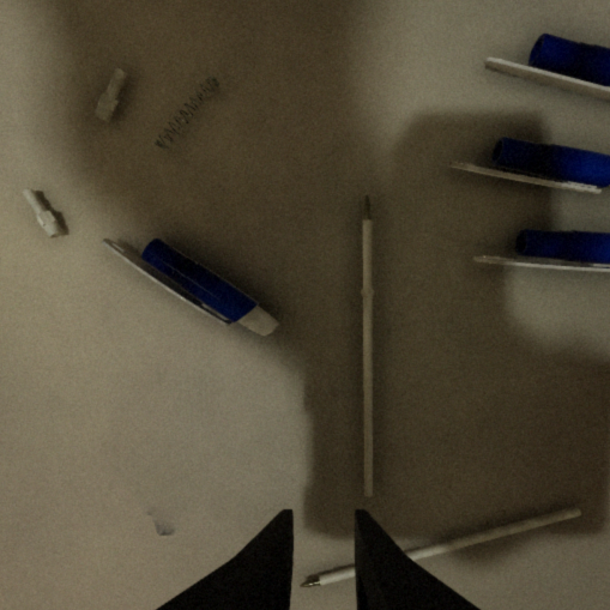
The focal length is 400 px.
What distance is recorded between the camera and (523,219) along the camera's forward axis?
0.132 m

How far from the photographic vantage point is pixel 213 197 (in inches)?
5.43

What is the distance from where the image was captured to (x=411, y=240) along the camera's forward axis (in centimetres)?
13.5

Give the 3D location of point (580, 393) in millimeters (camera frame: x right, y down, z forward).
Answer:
(99, 31, 139)

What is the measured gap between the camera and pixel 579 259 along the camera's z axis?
124mm

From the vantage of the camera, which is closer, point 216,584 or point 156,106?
point 216,584

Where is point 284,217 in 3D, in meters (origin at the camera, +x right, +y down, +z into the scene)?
(-0.006, -0.030, 0.137)

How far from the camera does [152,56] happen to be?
0.434 ft

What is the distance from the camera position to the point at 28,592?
6.56 inches

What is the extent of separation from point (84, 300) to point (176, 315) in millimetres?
33

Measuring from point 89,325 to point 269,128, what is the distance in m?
0.093

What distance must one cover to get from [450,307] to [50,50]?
15.8cm

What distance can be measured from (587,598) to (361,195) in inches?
6.89

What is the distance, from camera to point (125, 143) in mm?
137

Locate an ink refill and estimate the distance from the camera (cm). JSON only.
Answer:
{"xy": [368, 459], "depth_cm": 14.5}

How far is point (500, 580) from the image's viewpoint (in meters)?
0.153

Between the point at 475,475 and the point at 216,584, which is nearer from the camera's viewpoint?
the point at 216,584
